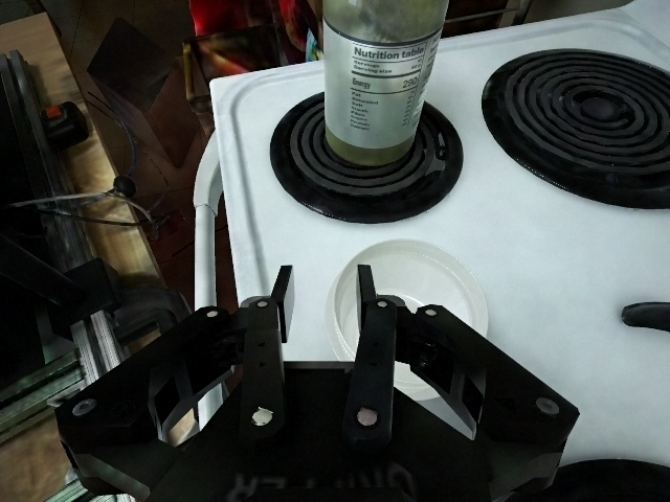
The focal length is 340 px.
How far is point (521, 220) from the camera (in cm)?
29.9
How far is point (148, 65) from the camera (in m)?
1.42
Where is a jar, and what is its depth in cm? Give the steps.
Location: (375, 100)
Opposite edges: (324, 83), (428, 83)
Span in pixels = 428 - 324 = 104 px
Actual span: about 8.0 cm
Distance = focal length * actual span / span in pixels = 340 * 8.0 / 104 = 26.2 cm
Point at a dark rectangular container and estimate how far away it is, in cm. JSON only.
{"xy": [173, 130], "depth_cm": 144.1}
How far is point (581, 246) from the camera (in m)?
0.28
